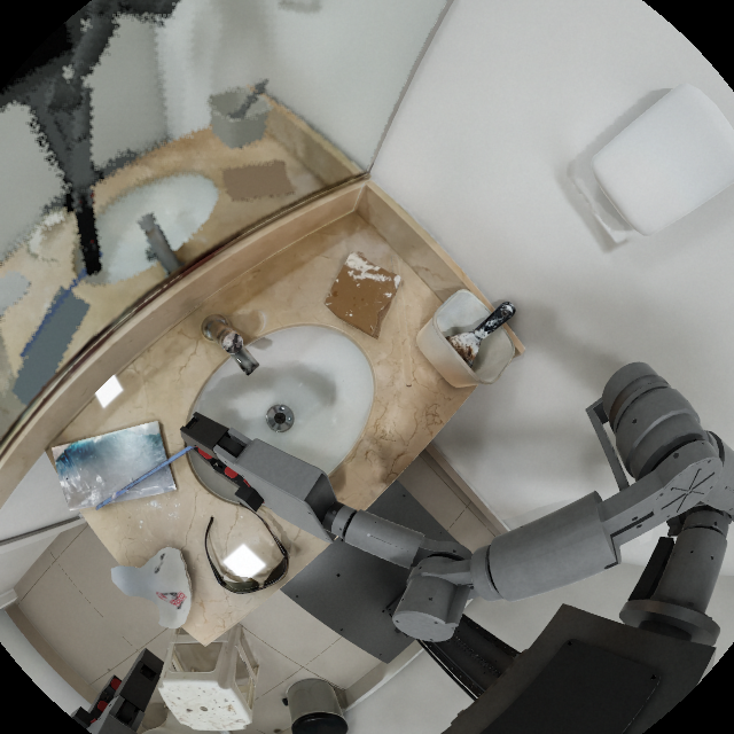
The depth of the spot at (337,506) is 37.0 centimetres.
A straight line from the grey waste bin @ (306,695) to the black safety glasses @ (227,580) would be 120.0 centimetres long.
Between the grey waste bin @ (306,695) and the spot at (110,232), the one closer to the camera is the spot at (110,232).
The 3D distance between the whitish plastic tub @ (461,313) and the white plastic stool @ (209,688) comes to 140.9 centimetres.
